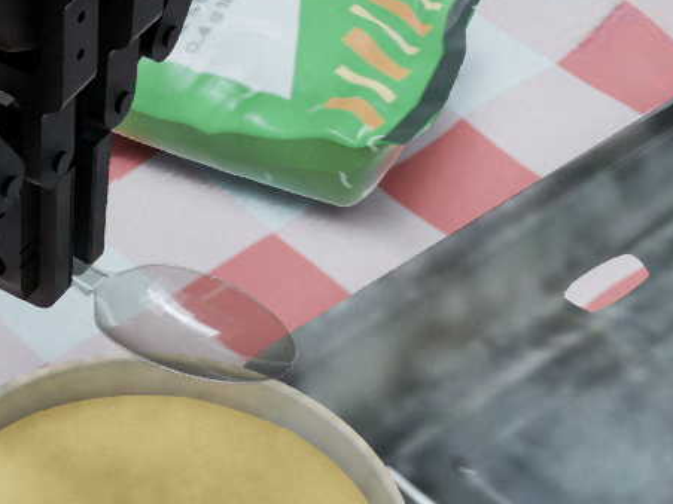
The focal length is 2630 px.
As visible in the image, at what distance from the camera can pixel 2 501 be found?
1.948 feet

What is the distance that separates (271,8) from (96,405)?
0.537 feet

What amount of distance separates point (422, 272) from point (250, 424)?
3.87 inches

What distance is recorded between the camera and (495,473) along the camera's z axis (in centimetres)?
67.5

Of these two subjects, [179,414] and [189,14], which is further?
[189,14]

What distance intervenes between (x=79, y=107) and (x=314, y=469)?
0.393 feet

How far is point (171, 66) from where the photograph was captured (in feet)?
2.399

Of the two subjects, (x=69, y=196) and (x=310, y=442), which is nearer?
(x=69, y=196)

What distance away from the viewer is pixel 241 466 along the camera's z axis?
0.611 m

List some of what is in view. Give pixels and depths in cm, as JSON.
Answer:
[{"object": "transparent spoon", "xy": [210, 326], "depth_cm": 55.8}]

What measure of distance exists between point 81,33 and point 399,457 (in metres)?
0.209

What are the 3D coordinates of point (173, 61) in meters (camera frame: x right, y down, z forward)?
(-0.045, -0.053, 0.732)

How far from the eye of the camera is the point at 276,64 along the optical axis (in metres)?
0.732

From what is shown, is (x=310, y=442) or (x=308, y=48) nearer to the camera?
(x=310, y=442)

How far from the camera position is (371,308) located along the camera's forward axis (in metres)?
0.689

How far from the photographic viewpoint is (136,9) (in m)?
0.516

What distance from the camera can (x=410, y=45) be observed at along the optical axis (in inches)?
29.44

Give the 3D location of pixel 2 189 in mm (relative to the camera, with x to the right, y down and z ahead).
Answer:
(-64, -12, 505)
